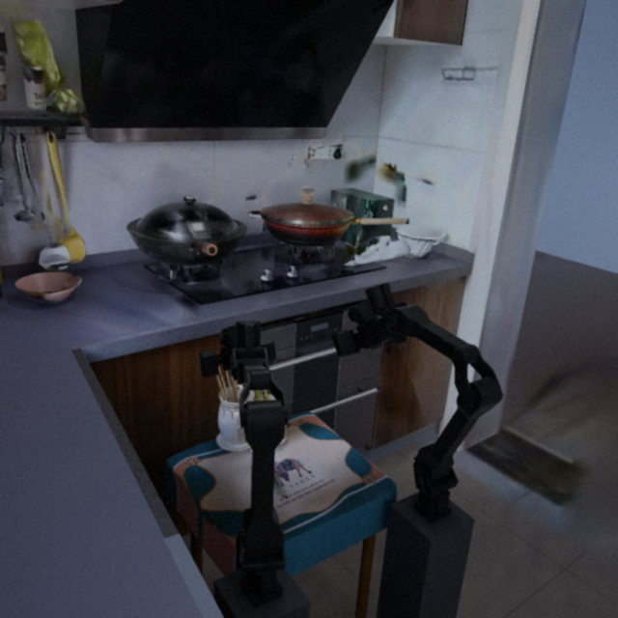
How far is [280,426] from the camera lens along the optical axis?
3.401 ft

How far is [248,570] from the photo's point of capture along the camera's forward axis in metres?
1.112

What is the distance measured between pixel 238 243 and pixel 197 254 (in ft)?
0.520

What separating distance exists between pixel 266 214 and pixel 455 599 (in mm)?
1343

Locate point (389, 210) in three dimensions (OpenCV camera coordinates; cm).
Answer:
(32.6, -40.0, 239.0)

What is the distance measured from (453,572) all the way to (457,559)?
3.7 centimetres

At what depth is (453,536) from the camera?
136.0cm

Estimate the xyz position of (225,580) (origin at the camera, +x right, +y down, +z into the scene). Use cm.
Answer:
(-16.7, 54.5, 118.6)

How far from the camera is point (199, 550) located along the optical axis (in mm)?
1650

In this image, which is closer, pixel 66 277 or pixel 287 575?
pixel 287 575

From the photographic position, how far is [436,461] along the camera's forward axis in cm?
132.5

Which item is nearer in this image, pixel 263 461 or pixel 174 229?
pixel 263 461

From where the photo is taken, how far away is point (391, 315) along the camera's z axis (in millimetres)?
1350

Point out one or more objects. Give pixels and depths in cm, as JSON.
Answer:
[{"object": "red pan", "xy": [280, 219], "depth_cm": 205.6}, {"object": "wok", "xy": [209, 226], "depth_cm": 181.4}, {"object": "pink dish", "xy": [56, 286], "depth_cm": 176.8}, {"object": "bowl", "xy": [416, 241], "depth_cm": 227.4}]

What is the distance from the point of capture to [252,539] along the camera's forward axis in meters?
1.108

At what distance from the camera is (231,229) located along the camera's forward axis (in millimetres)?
1875

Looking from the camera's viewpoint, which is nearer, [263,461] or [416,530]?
[263,461]

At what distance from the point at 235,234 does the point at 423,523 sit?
1.033 m
